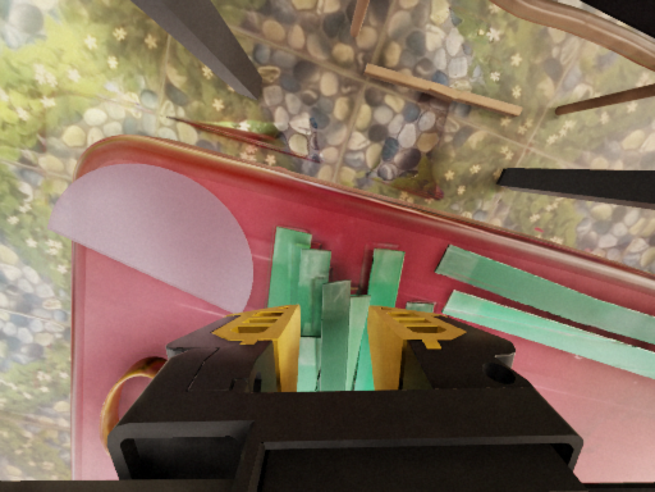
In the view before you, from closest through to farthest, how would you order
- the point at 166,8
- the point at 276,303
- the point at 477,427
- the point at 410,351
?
the point at 477,427 → the point at 410,351 → the point at 276,303 → the point at 166,8

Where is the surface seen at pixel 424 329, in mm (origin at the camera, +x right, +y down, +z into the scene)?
(30, 26, 81)

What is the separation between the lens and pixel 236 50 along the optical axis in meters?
0.369

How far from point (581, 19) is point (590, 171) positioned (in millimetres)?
277

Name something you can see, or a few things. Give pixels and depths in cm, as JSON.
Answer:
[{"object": "green strip", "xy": [337, 322], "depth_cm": 13.4}, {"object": "flat semicircle", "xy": [184, 226], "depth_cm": 12.6}, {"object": "chair", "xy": [545, 12], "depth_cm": 23.2}]

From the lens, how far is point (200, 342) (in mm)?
63

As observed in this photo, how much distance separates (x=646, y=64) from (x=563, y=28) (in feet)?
0.319

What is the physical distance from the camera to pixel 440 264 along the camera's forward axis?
0.448 feet

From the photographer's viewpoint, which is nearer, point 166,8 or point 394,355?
point 394,355

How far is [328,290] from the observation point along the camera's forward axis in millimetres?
127

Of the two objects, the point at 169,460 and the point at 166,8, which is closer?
the point at 169,460

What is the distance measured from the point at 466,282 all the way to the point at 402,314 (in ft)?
0.192

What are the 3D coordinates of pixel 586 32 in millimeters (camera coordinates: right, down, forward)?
(242, -199, 240)

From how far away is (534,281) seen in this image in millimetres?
141

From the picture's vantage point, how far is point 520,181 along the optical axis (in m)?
0.549

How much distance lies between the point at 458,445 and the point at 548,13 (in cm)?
35.7

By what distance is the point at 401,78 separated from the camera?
530 mm

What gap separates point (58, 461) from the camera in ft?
2.796
